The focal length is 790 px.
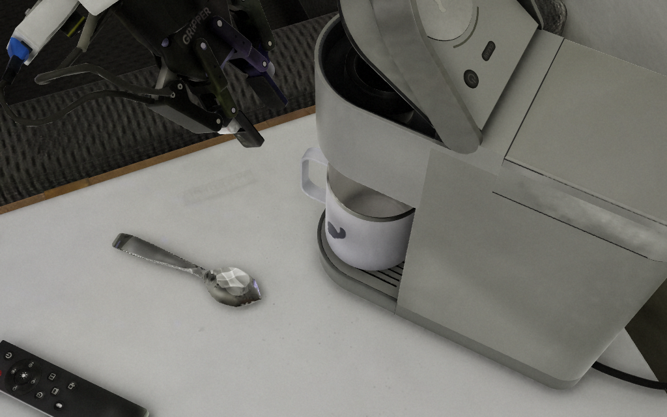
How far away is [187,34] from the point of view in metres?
0.60

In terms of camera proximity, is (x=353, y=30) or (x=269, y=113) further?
(x=269, y=113)

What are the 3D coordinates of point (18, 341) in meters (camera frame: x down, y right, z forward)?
(0.120, -0.286, 0.715)

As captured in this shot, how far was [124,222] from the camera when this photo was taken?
78.0cm

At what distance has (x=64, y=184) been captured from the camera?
910 millimetres

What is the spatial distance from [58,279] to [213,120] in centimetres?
25.4

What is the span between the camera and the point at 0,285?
0.74 metres

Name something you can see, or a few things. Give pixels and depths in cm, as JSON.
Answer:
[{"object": "silver spoon", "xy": [223, 283], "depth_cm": 74.5}, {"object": "power cord", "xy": [649, 382], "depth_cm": 68.0}]

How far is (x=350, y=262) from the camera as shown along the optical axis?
716 mm

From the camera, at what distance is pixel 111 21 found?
1234 millimetres

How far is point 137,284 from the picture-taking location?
74.6 centimetres

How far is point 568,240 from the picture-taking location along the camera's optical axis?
0.50 m

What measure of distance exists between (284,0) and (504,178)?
34.36 inches

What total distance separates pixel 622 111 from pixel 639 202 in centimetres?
6.6

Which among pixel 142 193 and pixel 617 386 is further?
pixel 142 193

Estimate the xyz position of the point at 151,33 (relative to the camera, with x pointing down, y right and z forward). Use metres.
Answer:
(-0.128, -0.133, 0.574)

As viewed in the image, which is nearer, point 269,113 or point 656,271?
point 656,271

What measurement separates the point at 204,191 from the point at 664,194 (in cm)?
47.2
